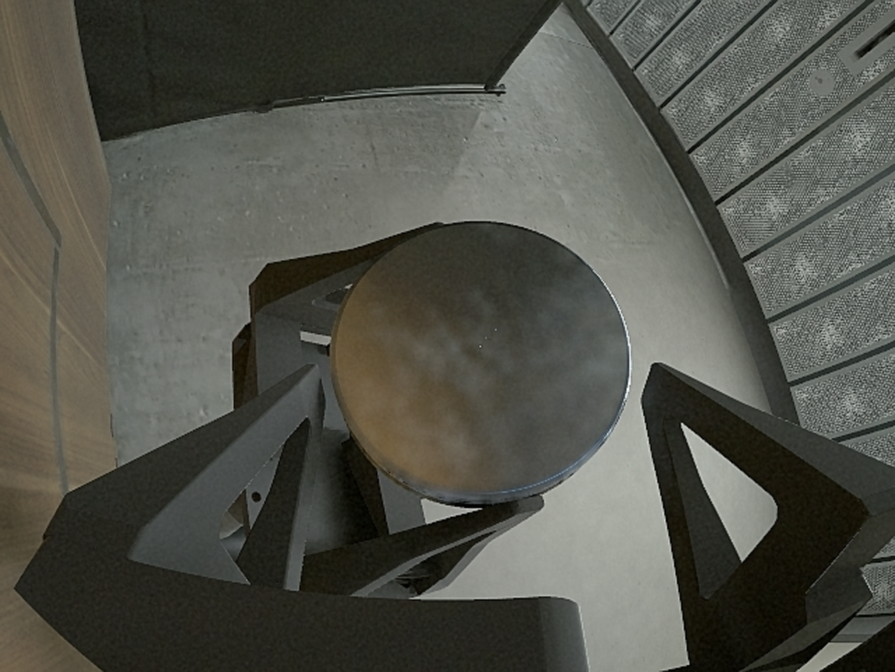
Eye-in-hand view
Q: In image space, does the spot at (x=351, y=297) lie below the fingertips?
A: no
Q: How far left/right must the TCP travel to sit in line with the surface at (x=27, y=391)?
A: left by 35.9cm
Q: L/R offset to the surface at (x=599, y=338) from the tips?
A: right by 3.1cm
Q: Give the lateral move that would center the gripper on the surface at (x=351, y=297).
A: left by 3.8cm
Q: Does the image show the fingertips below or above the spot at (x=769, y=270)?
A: below
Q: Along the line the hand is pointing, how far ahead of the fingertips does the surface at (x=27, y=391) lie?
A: around 10.6cm
